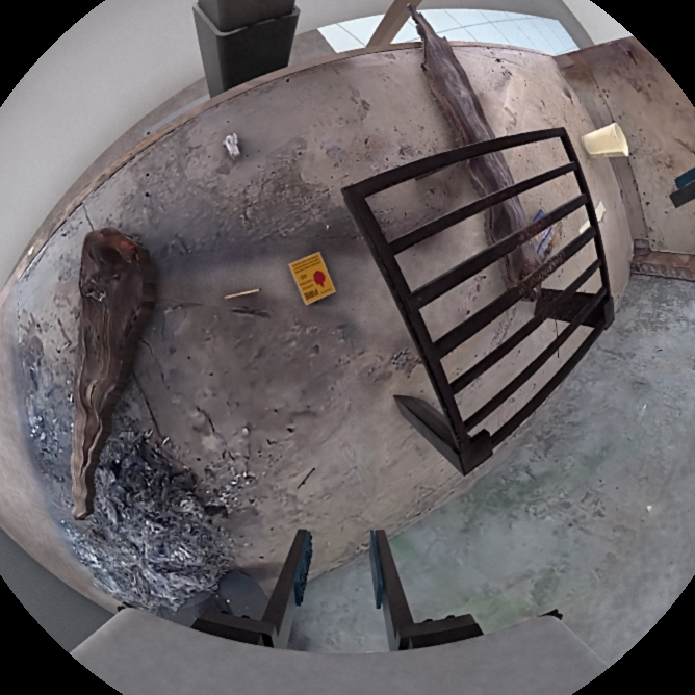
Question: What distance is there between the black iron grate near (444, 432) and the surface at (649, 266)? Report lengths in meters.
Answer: ~0.876 m

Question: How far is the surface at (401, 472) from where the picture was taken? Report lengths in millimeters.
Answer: ~422 mm

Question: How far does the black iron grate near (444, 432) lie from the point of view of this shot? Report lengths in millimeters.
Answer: ~289 mm

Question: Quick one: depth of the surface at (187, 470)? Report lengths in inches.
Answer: ~12.4 in

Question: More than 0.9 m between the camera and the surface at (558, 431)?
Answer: no

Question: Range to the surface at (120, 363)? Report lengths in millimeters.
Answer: ~253 mm

